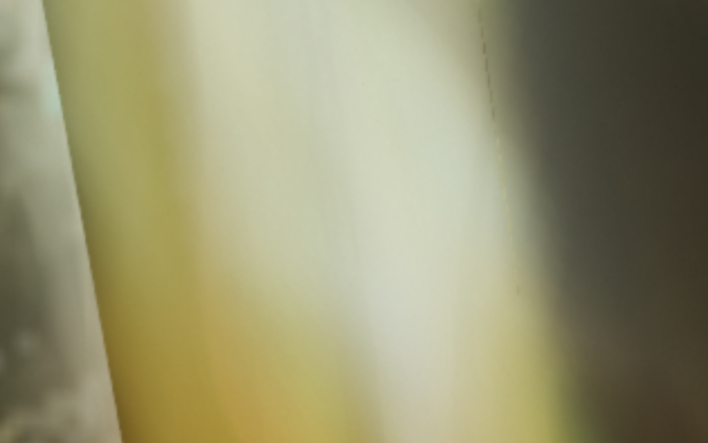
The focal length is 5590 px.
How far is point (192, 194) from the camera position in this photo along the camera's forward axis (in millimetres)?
3152

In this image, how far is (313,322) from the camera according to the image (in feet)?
10.086

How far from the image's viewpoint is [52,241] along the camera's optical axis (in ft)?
10.831

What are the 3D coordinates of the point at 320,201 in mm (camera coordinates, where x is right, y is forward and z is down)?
(-18, 3007, -11)

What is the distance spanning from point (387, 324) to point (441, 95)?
7.87 inches

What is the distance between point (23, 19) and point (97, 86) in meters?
0.063

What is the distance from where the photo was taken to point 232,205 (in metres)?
3.110

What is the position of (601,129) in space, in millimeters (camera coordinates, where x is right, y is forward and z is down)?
(119, 2698, -44)

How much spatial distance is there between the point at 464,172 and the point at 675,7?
28.0 cm

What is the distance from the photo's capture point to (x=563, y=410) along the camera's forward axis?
2.848 metres

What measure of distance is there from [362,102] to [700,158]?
0.334 meters

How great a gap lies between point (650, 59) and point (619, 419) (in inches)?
9.55

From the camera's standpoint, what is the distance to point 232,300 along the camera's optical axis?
315.9 centimetres

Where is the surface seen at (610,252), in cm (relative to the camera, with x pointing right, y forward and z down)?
(12.6, 273.8, 1.5)

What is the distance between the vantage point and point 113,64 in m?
3.180

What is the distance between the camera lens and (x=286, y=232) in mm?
3061

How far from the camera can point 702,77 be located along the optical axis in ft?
8.505
